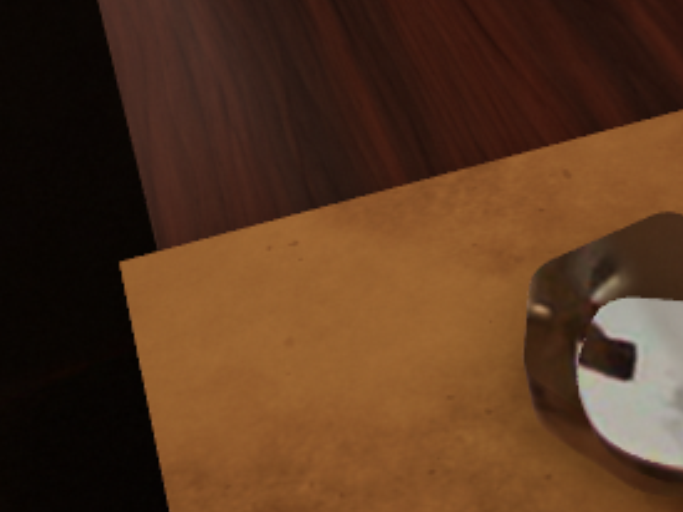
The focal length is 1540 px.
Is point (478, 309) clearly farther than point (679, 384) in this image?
Yes

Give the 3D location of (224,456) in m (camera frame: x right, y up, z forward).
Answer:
(-0.028, -0.048, 0.372)

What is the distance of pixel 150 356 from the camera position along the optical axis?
40.5 centimetres

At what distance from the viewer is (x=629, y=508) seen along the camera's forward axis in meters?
0.334

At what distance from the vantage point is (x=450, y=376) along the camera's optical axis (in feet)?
1.232

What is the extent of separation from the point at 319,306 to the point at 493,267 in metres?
0.047

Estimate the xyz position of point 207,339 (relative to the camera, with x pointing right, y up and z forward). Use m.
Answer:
(-0.035, -0.022, 0.405)

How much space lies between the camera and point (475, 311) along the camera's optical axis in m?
0.391

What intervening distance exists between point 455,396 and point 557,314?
0.109 ft

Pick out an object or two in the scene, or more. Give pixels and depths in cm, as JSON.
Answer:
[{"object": "white oval slab", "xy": [644, 413], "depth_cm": 32.0}]

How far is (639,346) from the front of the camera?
33.5cm

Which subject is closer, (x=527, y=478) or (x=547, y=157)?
(x=527, y=478)

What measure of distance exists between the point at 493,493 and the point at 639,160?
12.0cm

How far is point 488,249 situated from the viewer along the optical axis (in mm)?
407

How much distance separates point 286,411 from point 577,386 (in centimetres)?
7.8

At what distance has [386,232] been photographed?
16.62 inches

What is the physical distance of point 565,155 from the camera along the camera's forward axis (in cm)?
43.0

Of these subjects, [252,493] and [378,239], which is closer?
[252,493]
